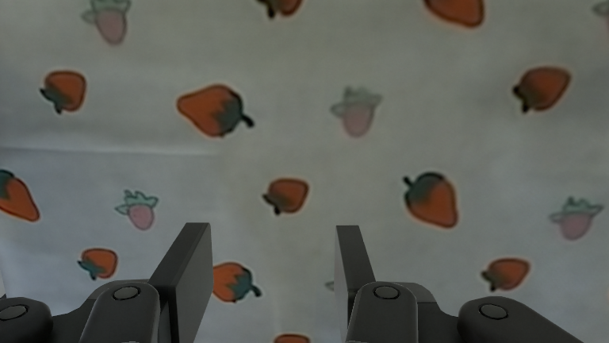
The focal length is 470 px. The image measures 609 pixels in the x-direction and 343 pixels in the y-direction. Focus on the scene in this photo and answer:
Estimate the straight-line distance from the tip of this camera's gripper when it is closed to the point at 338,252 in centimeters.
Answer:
2.3

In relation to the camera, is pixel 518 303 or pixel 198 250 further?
pixel 198 250

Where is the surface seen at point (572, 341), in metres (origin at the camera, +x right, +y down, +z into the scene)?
(0.044, 0.028, 0.076)

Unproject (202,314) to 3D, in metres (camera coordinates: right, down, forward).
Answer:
(-0.027, 0.038, 0.124)

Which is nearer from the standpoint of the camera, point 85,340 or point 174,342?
point 85,340

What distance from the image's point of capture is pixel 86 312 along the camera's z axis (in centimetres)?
9.4

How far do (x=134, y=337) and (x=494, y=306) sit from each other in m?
0.06

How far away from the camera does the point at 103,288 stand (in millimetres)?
102

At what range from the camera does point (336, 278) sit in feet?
0.42

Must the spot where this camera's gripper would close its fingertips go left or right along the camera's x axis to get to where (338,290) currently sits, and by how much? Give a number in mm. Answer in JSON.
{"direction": "right", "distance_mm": 18}

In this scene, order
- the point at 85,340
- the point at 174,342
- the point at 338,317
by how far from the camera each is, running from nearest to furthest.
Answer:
1. the point at 85,340
2. the point at 174,342
3. the point at 338,317

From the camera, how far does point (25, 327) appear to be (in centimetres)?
8.1

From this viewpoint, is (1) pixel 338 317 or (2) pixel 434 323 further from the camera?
(1) pixel 338 317

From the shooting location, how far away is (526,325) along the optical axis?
0.263 ft

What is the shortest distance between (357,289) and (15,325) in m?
0.06

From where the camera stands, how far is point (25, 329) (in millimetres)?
81

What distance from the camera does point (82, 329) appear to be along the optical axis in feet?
0.29

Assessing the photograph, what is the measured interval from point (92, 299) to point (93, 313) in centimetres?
1.6

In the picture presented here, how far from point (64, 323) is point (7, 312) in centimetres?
1.0

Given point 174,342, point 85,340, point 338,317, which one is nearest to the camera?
point 85,340

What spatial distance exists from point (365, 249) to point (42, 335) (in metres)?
0.07

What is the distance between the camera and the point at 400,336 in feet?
0.25

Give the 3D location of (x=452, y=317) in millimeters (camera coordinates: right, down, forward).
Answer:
(29, 29, 93)

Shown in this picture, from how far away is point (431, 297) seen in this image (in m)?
0.10

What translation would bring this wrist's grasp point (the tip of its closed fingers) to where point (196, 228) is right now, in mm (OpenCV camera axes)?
(-20, -9, -10)

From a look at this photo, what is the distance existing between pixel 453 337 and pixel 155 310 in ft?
0.18
